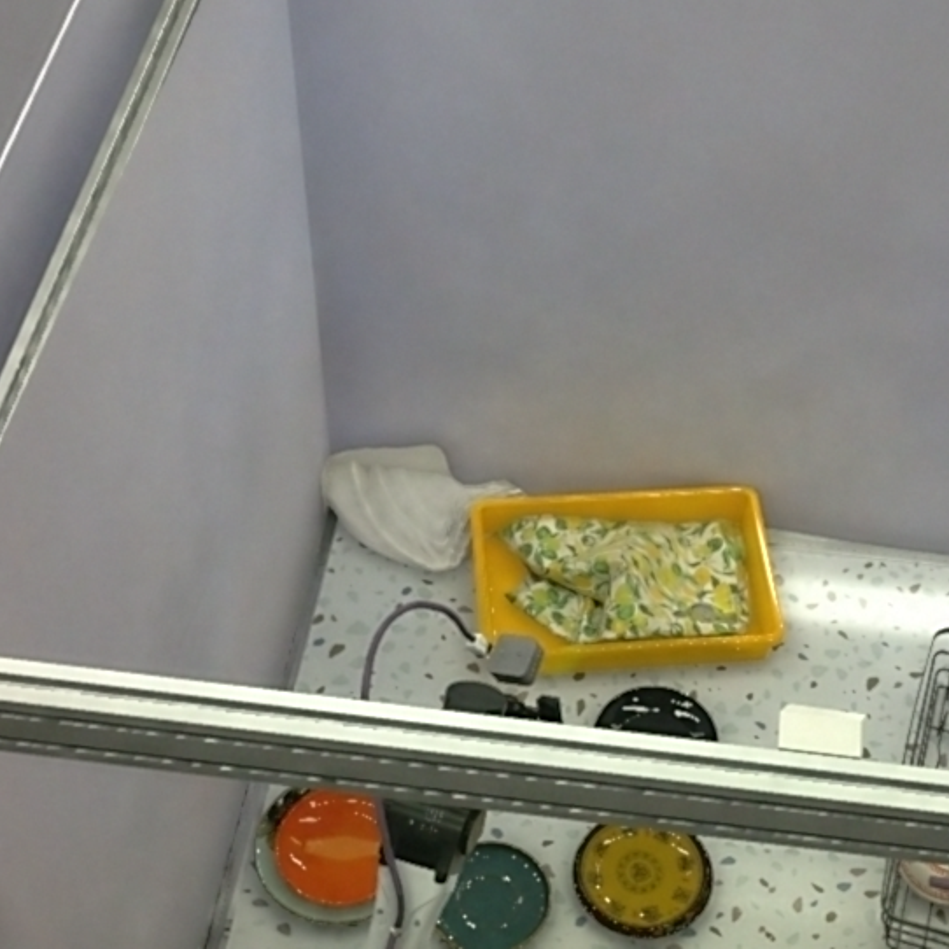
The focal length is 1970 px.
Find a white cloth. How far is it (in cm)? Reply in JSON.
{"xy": [419, 515], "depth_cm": 255.6}
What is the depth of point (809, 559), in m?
2.582
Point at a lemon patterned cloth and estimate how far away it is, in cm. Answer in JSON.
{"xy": [597, 590], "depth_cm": 246.9}
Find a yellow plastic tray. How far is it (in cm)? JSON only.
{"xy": [764, 618], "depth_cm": 248.5}
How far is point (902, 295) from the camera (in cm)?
228.1
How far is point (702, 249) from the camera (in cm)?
226.5
